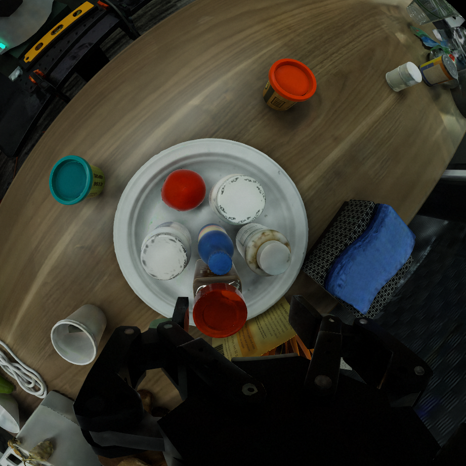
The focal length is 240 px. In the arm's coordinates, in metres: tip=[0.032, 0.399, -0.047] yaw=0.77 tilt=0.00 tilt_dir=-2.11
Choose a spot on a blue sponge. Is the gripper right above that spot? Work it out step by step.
Blue sponge: at (390, 232)
Going straight down, the gripper lands at: (236, 296)
Error right in the image ≈ 0.165 m
Error up in the image ≈ 0.051 m
Image right, in the arm's axes = (cos(yaw), sin(yaw)) = (cos(0.77), sin(0.77)) = (0.718, 0.696)
Image up, in the arm's axes = (-sin(yaw), cos(yaw)) = (-0.696, 0.718)
Move = error right · image right + error up · image up = 0.165 · (0.718, 0.696) + 0.051 · (-0.696, 0.718) = (0.083, 0.151) m
New position = tip + move = (0.032, 0.399) + (0.083, 0.151) = (0.115, 0.550) m
Distance to move = √(0.083² + 0.151²) = 0.172 m
Lined up (within 0.02 m)? 0.172 ≥ 0.02, so no
